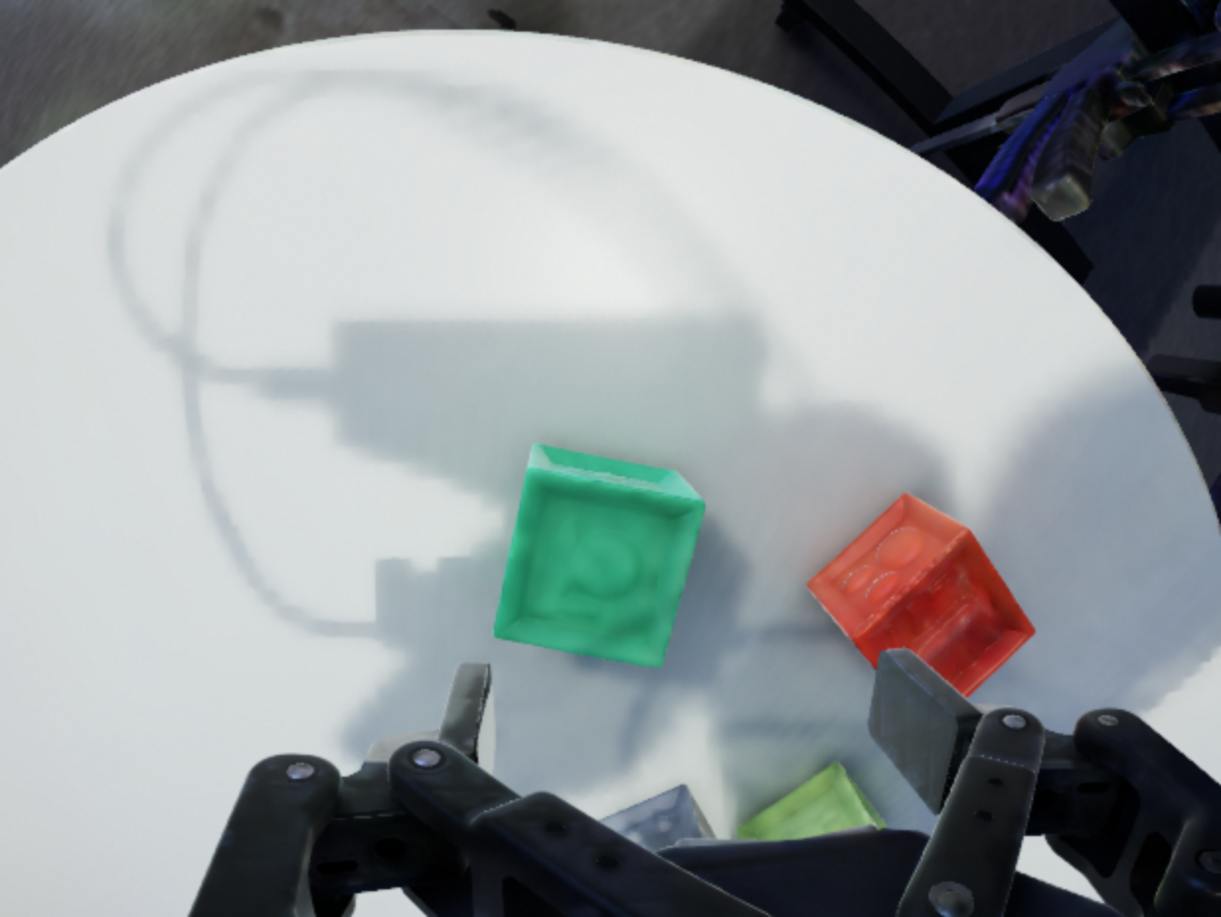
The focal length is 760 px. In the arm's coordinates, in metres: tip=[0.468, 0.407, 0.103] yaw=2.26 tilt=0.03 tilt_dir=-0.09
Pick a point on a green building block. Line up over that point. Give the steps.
Green building block: at (560, 583)
Where the gripper would land: (651, 586)
Gap right in the picture ~ -0.028 m
Gap up in the picture ~ 0.001 m
Picture right, in the arm's axes = (cos(yaw), sin(yaw)) = (cos(2.26), sin(2.26)) = (-0.636, 0.772)
Picture up, in the arm's axes = (-sin(yaw), cos(yaw)) = (-0.772, -0.636)
Move = gap right * picture right + gap up * picture up = -0.028 * (-0.636, 0.772) + 0.001 * (-0.772, -0.636) = (0.017, -0.022) m
Target = tip + move = (0.468, 0.407) + (0.017, -0.022) = (0.485, 0.385) m
Length of the move = sqrt(0.017**2 + (-0.022)**2) = 0.028 m
Lined up before the move (within 0.02 m)? 0.028 >= 0.02, so no
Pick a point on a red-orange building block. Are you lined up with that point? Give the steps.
Red-orange building block: at (894, 597)
Where the gripper would land: (651, 586)
Gap right in the picture ~ 0.079 m
Gap up in the picture ~ -0.004 m
Picture right, in the arm's axes = (cos(yaw), sin(yaw)) = (cos(2.26), sin(2.26)) = (-0.636, 0.772)
Picture up, in the arm's axes = (-sin(yaw), cos(yaw)) = (-0.772, -0.636)
Move = gap right * picture right + gap up * picture up = 0.079 * (-0.636, 0.772) + (-0.004) * (-0.772, -0.636) = (-0.047, 0.064) m
Target = tip + move = (0.468, 0.407) + (-0.047, 0.064) = (0.421, 0.471) m
Length of the move = sqrt((-0.047)**2 + 0.064**2) = 0.079 m
Lined up (within 0.02 m)? 0.079 >= 0.02, so no
